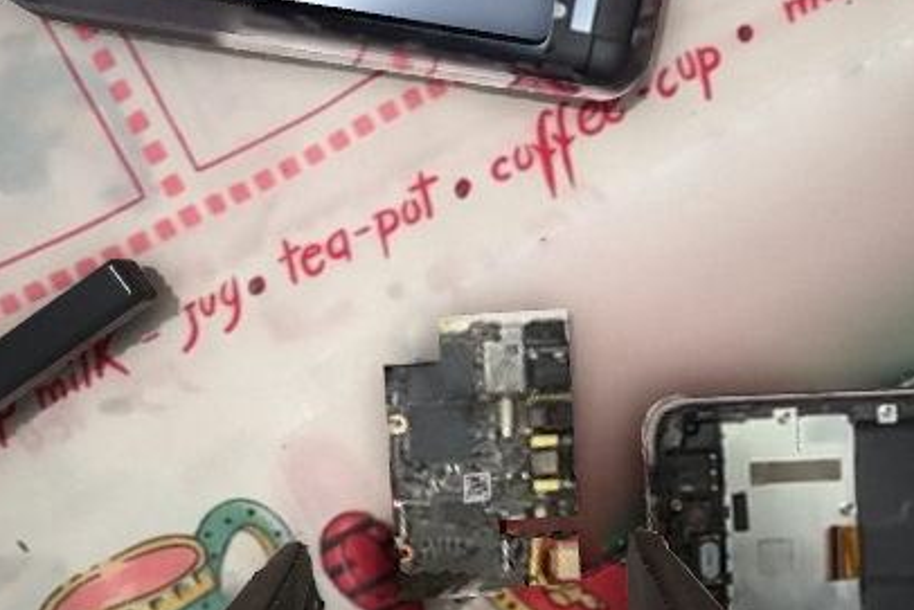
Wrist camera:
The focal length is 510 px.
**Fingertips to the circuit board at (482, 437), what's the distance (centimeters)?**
Distance is 2.7 cm.

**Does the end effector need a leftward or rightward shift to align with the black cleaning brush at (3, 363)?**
The answer is left.

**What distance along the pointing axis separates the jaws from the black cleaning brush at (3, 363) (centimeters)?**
3.1 cm ahead.

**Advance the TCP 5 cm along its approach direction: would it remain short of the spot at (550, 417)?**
No

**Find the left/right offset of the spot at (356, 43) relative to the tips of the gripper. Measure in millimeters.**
About 24 mm left, I think.

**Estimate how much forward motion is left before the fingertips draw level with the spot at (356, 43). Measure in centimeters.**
Looks like 6.7 cm.

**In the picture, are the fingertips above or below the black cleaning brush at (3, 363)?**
In the picture, the fingertips are below the black cleaning brush at (3, 363).

